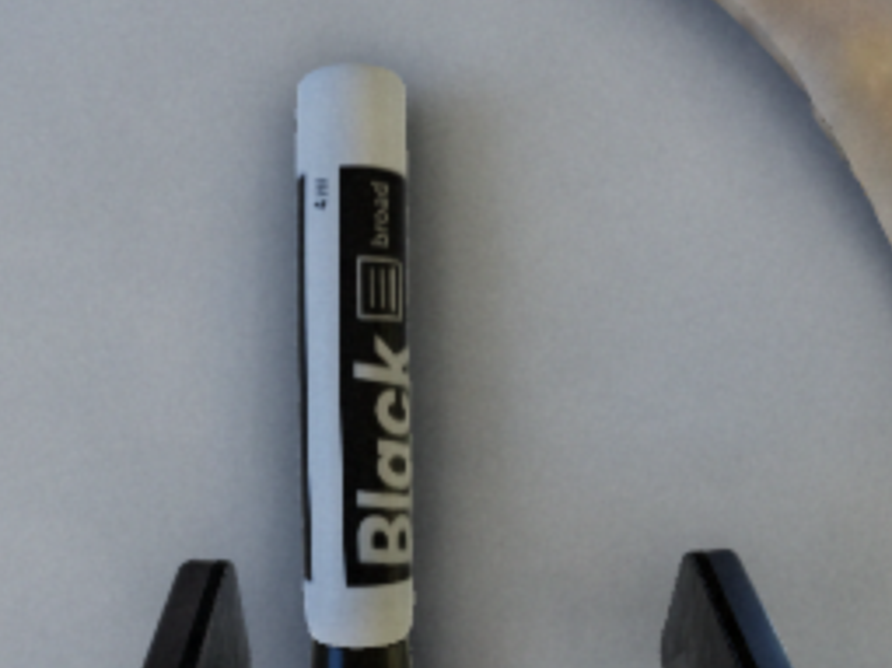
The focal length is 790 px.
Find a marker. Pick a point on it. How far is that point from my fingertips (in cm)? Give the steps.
Where the fingertips would meet: at (458, 600), depth ≈ 9.4 cm
Marker: at (348, 187), depth ≈ 12.1 cm
Forward = object depth − fingertip depth = 12.1 − 9.4 = 2.7 cm
Right of the fingertips ≈ -1.6 cm
Down from the fingertips ≈ -5.4 cm
Straight-line distance = √(forward² + right² + down²) = √(2.7² + (-1.6)² + (-5.4)²) = 6.2 cm
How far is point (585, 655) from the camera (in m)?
0.123
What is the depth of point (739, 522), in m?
0.128
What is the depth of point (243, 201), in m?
0.138
